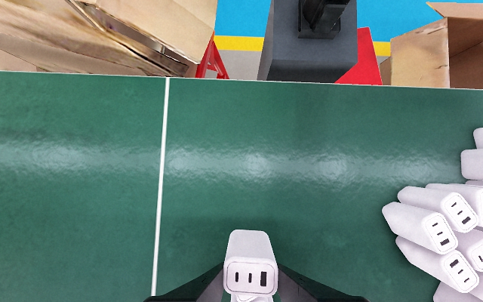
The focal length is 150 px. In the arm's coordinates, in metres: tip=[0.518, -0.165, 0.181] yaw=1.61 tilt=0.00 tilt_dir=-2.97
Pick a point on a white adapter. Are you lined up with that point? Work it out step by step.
White adapter: at (466, 277)
Where the gripper would land: (247, 227)
Error right in the picture ≈ 0.244 m
Error up in the picture ≈ -0.033 m
Picture right, in the arm's axes = (cos(yaw), sin(yaw)) = (cos(1.61), sin(1.61)) = (-0.039, 0.999)
Picture up, in the arm's axes = (-sin(yaw), cos(yaw)) = (-0.999, -0.039)
Move = error right × picture right + error up × picture up = 0.244 × (-0.039, 0.999) + (-0.033) × (-0.999, -0.039) = (0.023, 0.245) m
New position = tip + move = (0.518, -0.165) + (0.023, 0.245) = (0.541, 0.080) m
Distance to move = √(0.023² + 0.245²) = 0.246 m
Lined up (within 0.02 m)? 0.246 ≥ 0.02, so no
